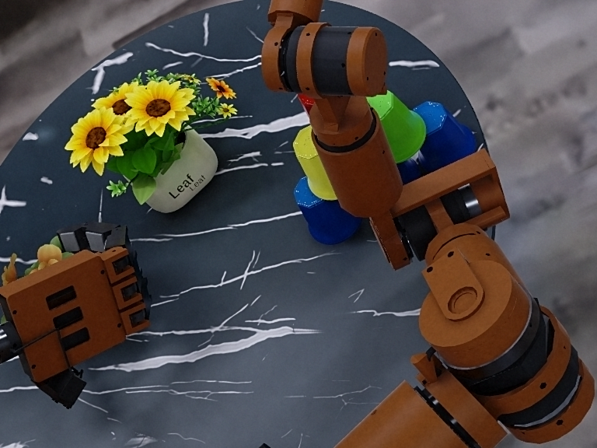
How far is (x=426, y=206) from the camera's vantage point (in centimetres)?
145.3

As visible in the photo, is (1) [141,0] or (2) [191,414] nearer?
(2) [191,414]

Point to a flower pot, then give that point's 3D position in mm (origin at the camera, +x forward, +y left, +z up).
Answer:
(177, 154), at (1719, 157, 90)

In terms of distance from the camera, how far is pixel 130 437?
1.649 m

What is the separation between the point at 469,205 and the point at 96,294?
1.505 feet

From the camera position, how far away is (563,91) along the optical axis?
247.2 cm

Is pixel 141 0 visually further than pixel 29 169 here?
Yes

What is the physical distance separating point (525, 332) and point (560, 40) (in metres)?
1.502

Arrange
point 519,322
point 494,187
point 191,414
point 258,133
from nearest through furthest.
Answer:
point 519,322
point 494,187
point 191,414
point 258,133

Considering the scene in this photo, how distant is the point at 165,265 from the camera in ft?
5.746

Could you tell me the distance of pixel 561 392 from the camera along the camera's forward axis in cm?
116.4

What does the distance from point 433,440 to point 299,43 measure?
0.389 m

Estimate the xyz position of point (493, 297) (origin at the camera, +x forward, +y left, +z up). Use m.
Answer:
(1.128, -0.166, -0.063)

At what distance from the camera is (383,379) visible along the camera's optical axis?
154.0cm

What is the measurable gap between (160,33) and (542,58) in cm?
88.0

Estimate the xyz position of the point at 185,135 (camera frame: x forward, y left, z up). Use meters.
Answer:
(1.749, 0.150, 0.117)

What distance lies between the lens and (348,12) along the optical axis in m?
1.823

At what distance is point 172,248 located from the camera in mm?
1760
